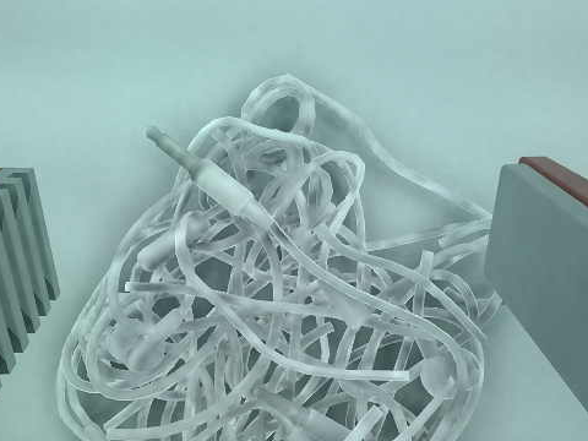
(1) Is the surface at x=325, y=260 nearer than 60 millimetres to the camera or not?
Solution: No
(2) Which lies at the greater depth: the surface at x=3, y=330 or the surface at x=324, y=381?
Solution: The surface at x=324, y=381
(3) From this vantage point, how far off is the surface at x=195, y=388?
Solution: 135 millimetres
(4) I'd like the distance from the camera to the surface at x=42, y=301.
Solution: 72 millimetres
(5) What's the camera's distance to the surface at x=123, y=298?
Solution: 127 millimetres
